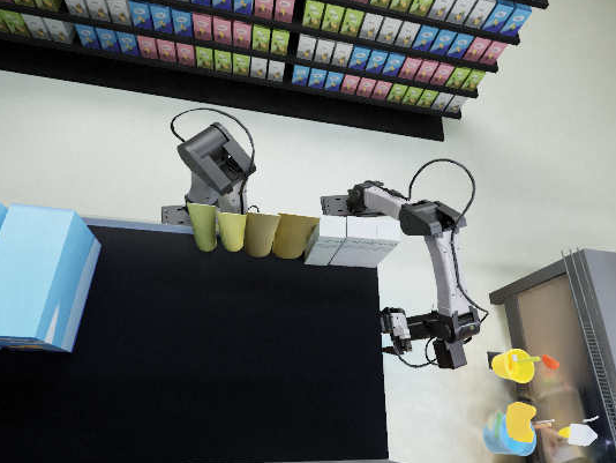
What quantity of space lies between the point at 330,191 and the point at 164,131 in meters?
1.105

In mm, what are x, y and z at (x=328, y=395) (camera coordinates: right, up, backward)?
(39, -308, -748)

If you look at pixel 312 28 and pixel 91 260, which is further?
pixel 312 28

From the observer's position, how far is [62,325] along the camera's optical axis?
659 mm

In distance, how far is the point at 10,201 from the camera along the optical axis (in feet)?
7.251

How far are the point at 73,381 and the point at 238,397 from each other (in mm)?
274

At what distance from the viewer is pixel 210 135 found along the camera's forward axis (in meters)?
0.776

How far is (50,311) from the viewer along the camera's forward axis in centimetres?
61.2

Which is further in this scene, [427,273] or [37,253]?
[427,273]

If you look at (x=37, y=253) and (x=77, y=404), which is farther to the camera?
(x=77, y=404)

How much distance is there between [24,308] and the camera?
23.10 inches

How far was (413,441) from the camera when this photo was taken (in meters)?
2.044

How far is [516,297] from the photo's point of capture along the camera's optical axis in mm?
2225

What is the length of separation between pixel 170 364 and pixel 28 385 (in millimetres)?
218

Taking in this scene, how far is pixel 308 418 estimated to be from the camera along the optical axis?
2.381 feet

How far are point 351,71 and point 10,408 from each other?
2.248 m

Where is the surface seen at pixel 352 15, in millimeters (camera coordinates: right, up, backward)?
(235, 1126, -2088)

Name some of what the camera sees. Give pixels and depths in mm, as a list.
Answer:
- tall white box [366,228]: 736 mm
